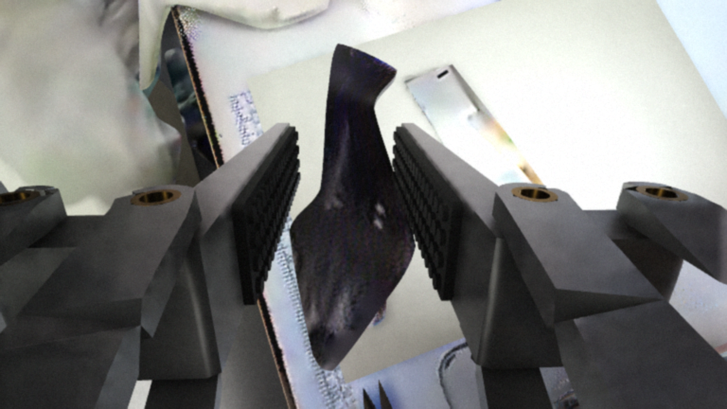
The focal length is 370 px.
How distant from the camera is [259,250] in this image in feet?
0.23

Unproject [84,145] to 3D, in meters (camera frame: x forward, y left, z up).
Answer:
(0.717, 0.537, 0.114)

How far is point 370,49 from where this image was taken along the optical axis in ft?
1.07

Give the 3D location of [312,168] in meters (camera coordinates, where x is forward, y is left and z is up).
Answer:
(0.302, 0.041, 0.029)

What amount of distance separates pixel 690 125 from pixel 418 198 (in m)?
0.36

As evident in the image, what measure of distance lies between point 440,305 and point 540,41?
0.25 metres

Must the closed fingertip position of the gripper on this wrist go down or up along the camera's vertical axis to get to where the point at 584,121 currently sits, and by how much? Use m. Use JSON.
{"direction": "up", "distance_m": 0.053}

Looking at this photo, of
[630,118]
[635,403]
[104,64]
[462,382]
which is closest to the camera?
[635,403]

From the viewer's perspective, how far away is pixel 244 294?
67mm

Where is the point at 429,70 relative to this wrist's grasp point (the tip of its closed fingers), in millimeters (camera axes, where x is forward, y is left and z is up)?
(192, -63, 99)

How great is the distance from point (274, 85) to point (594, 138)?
0.27 metres

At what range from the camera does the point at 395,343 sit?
27.7cm

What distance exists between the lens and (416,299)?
0.28 metres

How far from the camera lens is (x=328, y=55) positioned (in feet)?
1.07

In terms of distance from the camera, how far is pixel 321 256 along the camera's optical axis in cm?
13.1

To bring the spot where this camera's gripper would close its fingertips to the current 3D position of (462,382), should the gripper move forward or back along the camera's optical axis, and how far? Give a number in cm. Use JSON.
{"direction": "forward", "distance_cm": 14.5}

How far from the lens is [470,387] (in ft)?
0.91

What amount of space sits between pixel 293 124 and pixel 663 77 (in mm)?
325

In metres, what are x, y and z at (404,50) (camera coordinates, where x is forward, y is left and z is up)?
(0.328, -0.036, 0.135)

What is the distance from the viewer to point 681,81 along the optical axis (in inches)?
12.86

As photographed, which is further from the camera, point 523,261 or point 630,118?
point 630,118

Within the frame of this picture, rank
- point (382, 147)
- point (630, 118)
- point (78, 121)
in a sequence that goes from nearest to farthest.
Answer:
point (382, 147), point (630, 118), point (78, 121)

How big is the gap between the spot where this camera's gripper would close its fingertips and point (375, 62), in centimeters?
4.8

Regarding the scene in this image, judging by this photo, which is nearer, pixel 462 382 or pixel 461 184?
pixel 461 184

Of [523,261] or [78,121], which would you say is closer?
[523,261]

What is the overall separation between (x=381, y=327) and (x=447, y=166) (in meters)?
0.22

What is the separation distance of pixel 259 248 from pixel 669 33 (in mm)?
432
